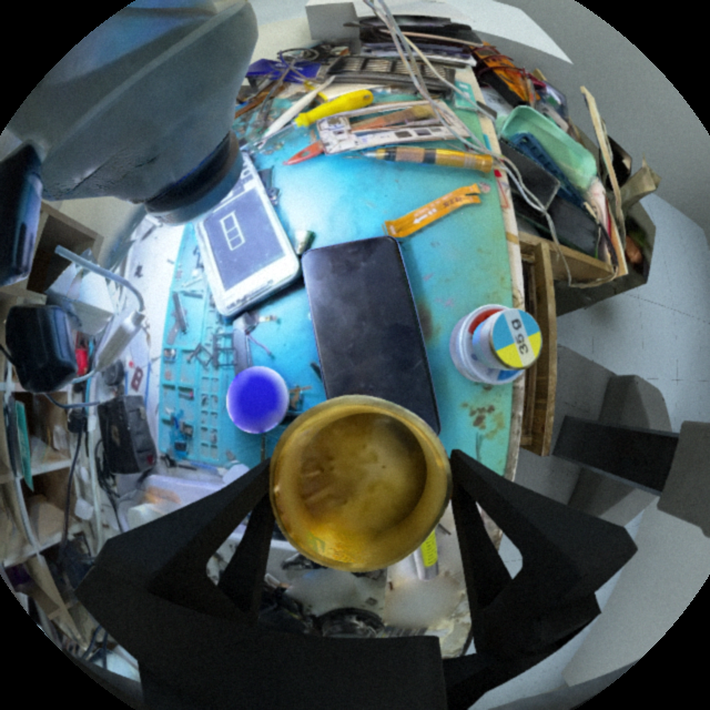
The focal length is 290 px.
nearer to lens (pixel column 498, row 315 / the orange flex cable at column 435, row 211): pixel column 498, row 315
nearer to lens (pixel column 285, row 117 / pixel column 424, row 556): pixel column 424, row 556
nearer to lens (pixel column 274, row 454 / pixel column 269, row 401): pixel column 274, row 454
the black adapter box at column 122, row 425 depth from viewpoint (centimeters): 19.2
Euclidean distance the black adapter box at column 122, row 425 to the orange flex cable at column 435, row 211 (centimeters): 33.4
pixel column 251, row 348 depth value (centimeters): 22.0
pixel column 269, row 401 → pixel column 498, row 315 length (centimeters): 15.9
pixel column 394, row 262 depth (from camera) (centimeters): 20.9
